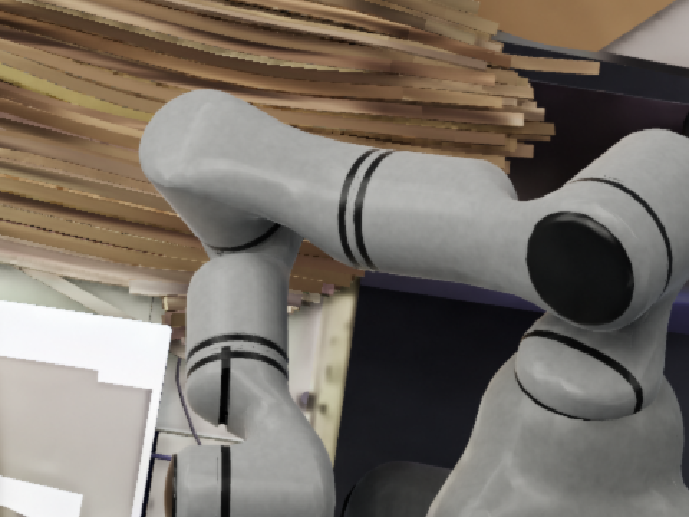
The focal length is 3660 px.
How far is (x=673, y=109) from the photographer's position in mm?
3036

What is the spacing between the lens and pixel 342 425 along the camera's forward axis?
334.2cm

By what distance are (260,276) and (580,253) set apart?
0.21 m

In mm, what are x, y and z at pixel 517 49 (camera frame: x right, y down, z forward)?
(162, -195, 3418)

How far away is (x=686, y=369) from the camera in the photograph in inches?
132.24

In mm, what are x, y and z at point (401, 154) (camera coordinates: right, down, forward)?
(32, -59, 2060)

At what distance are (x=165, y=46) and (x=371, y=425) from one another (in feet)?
3.25

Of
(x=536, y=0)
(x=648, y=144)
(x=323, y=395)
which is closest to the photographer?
(x=648, y=144)

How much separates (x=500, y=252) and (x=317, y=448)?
0.15 meters

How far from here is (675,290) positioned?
2.02 metres

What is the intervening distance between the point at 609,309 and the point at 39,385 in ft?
1.71

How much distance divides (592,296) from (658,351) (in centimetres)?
8.6

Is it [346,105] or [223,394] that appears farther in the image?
[346,105]

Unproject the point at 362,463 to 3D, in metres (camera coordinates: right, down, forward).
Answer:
(0.016, 0.186, 3.335)

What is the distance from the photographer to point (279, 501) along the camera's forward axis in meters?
1.98

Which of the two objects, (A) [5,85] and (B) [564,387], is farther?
(A) [5,85]

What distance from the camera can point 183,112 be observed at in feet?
6.87

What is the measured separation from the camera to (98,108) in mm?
2401

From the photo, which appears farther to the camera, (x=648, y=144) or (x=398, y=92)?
(x=398, y=92)

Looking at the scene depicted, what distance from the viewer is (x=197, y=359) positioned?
6.701 feet

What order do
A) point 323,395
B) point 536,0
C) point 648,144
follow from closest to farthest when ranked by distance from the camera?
point 648,144
point 323,395
point 536,0

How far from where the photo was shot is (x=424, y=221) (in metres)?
2.02

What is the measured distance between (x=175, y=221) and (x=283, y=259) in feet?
0.94
